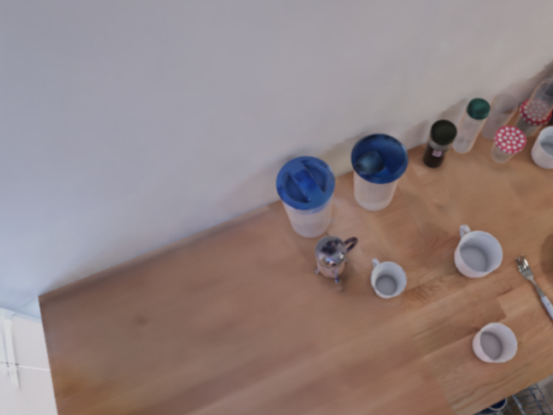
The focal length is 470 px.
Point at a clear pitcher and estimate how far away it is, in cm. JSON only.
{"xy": [370, 177], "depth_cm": 107.0}
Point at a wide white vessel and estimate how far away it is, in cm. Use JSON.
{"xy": [470, 250], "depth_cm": 120.8}
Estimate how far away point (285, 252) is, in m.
1.217
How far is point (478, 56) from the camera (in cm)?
105.5
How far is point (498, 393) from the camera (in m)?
1.069
